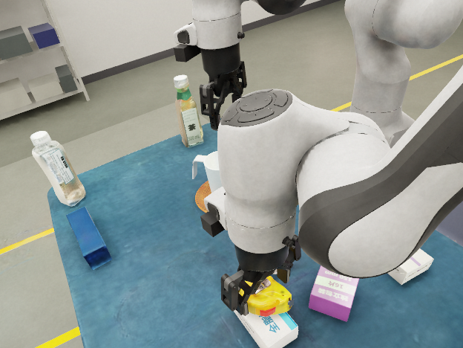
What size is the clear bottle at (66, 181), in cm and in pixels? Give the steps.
Physical span ≈ 17.4 cm
Endpoints: (44, 145), (78, 202)
Apparent span = √((78 - 44)² + (202 - 145)²) = 66 px
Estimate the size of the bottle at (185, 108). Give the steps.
Physical span ≈ 17.6 cm
Endpoints: (181, 88), (194, 145)
Apparent span = √((194 - 181)² + (145 - 88)²) = 58 px
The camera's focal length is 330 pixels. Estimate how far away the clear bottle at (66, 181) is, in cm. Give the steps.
Depth = focal length × physical span / apparent span = 330 × 17.4 / 66 = 87.0 cm
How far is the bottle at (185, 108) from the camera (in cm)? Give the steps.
Depth = focal length × physical span / apparent span = 330 × 17.6 / 58 = 100.1 cm
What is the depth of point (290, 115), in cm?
29.5
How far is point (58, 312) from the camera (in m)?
1.51
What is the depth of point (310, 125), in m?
0.31
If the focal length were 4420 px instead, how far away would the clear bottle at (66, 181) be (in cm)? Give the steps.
Depth = focal length × physical span / apparent span = 4420 × 17.4 / 66 = 1165.3 cm
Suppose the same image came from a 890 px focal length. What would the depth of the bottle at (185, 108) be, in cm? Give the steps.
Depth = focal length × physical span / apparent span = 890 × 17.6 / 58 = 270.1 cm
